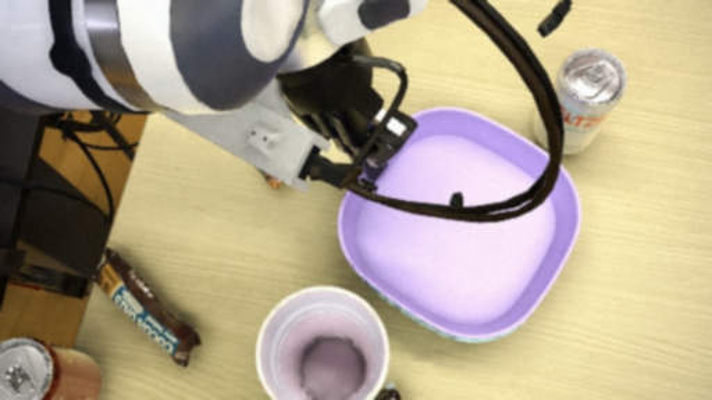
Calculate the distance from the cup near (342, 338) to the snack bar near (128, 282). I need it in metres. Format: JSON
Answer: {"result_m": 0.192}
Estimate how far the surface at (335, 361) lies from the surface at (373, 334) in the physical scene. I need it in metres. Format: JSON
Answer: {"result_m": 0.091}
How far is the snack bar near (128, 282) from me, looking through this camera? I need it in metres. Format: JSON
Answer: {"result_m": 0.611}
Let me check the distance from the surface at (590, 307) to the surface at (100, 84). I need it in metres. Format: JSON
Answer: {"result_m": 0.461}
